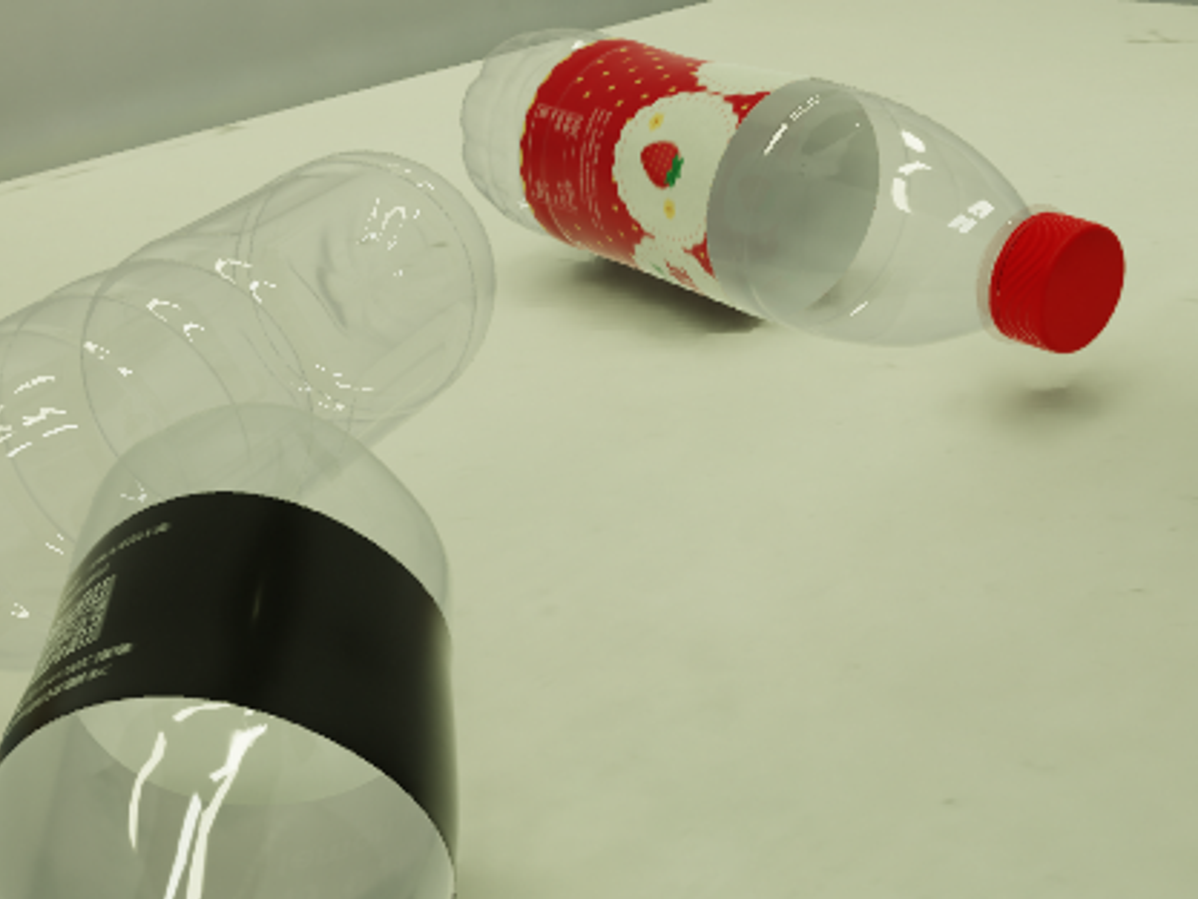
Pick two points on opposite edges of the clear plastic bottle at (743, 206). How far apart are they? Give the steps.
Actual size ≈ 6.2 cm
Edges: (712, 298), (790, 75)
Size in the image = √((790 - 712)² + (298 - 75)²) = 236 px
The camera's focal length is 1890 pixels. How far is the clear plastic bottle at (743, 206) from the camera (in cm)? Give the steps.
Depth = focal length × actual size / size in the image = 1890 × 6.2 / 236 = 49.7 cm
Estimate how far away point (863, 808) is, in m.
0.308
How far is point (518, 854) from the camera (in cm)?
30.1
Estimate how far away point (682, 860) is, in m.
0.297
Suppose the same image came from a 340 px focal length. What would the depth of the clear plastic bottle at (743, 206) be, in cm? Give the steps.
Depth = focal length × actual size / size in the image = 340 × 6.2 / 236 = 8.9 cm
